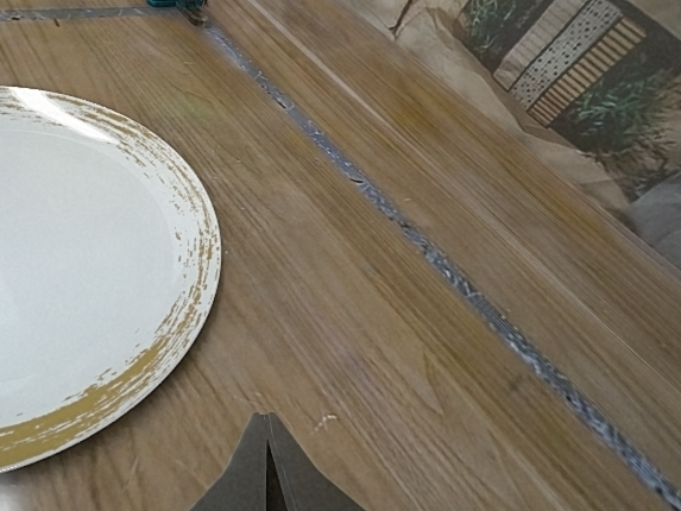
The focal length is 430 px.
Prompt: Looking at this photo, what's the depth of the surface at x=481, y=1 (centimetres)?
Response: 52.6 centimetres

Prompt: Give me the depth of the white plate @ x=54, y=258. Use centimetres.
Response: 22.6 centimetres

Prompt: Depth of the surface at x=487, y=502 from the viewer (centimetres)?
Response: 27.2 centimetres

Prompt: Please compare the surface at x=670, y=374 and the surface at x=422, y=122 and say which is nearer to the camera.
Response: The surface at x=670, y=374

